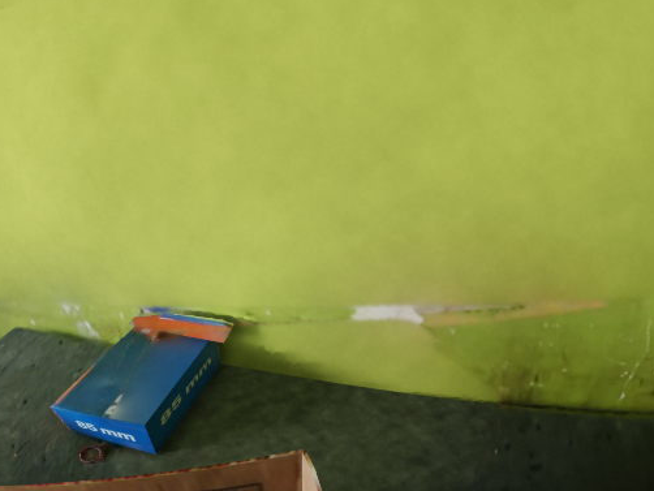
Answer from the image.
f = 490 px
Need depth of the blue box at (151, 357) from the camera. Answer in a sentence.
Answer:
The camera sees the blue box at (151, 357) at a depth of 677 millimeters.
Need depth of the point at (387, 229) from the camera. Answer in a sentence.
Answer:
The camera sees the point at (387, 229) at a depth of 637 millimeters.
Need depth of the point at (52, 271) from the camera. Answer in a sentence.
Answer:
The camera sees the point at (52, 271) at a depth of 780 millimeters.
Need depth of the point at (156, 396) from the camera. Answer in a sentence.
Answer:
The camera sees the point at (156, 396) at a depth of 601 millimeters.
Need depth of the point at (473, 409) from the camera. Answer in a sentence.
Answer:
The camera sees the point at (473, 409) at a depth of 682 millimeters.
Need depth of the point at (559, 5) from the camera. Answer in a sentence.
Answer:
The camera sees the point at (559, 5) at a depth of 488 millimeters.
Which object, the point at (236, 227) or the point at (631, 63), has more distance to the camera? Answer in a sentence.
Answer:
Comparing the point at (236, 227) with the point at (631, 63), the object at greater depth is the point at (236, 227).
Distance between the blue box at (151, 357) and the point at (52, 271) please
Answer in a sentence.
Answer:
The blue box at (151, 357) and the point at (52, 271) sit about 281 millimeters from each other.
